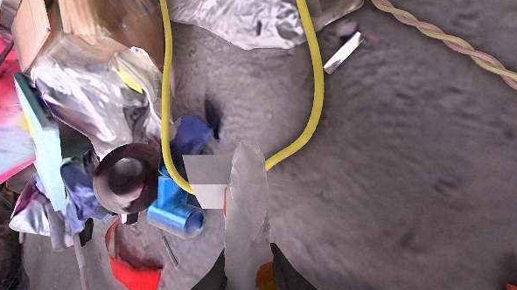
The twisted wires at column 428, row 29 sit 19.5 cm from the gripper's fingertips.
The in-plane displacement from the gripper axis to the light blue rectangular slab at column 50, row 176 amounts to 24.6 cm left and 3.5 cm up.
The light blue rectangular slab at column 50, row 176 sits 28.2 cm from the gripper's fingertips.
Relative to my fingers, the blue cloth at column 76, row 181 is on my left.
